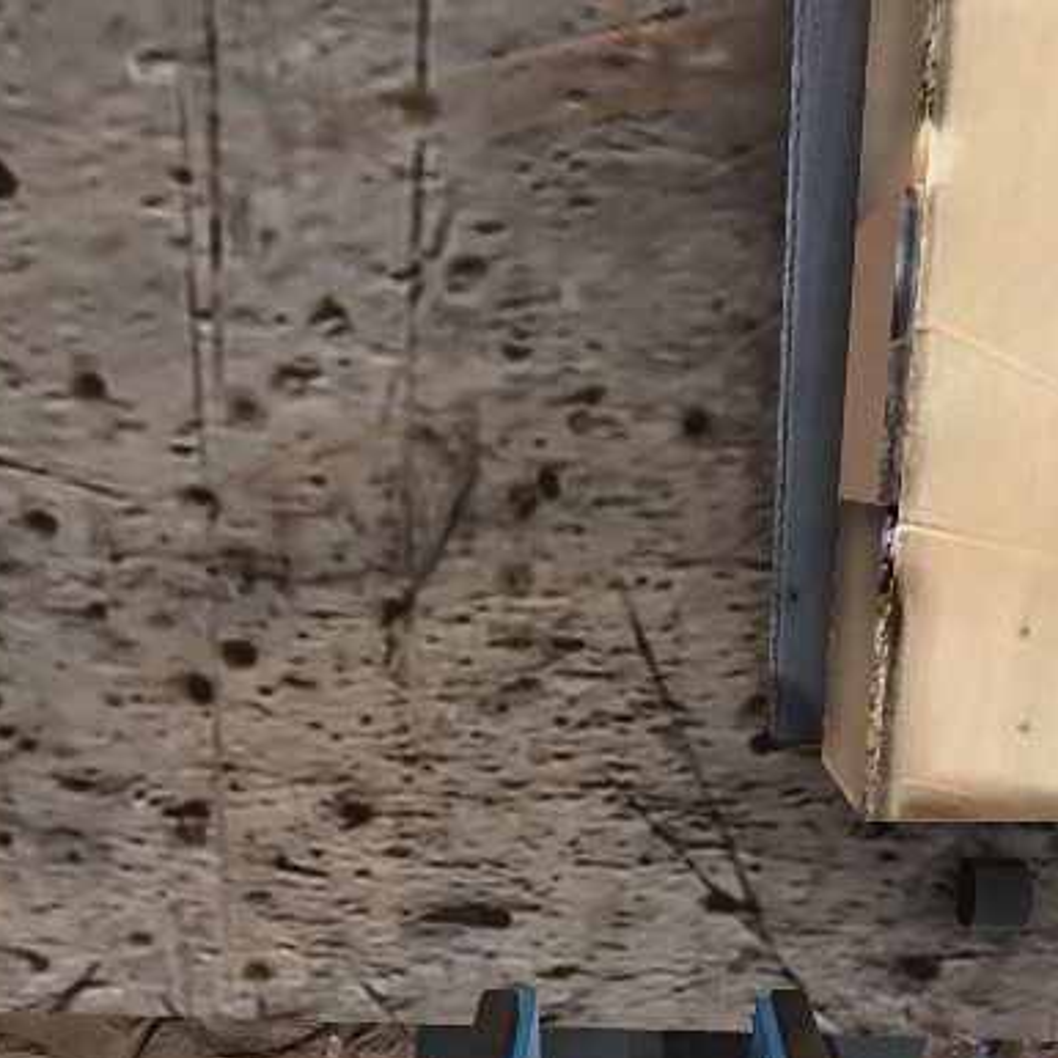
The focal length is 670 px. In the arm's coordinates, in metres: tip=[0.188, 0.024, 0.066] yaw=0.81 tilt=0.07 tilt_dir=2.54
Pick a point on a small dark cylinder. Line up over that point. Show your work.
Small dark cylinder: at (1007, 897)
Where the gripper would land: (638, 793)
Error right in the picture ≈ 0.101 m
Error up in the picture ≈ -0.025 m
Picture right, in the arm's axes = (cos(yaw), sin(yaw)) = (cos(0.81), sin(0.81)) = (0.689, 0.724)
Picture up, in the arm's axes = (-sin(yaw), cos(yaw)) = (-0.724, 0.689)
Move = error right · picture right + error up · picture up = 0.101 · (0.689, 0.724) + (-0.025) · (-0.724, 0.689) = (0.088, 0.056) m
Goal = tip + move = (0.188, 0.024) + (0.088, 0.056) = (0.276, 0.080) m
Length of the move = √(0.088² + 0.056²) = 0.104 m
Lined up before the move (within 0.02 m)? 0.104 ≥ 0.02, so no
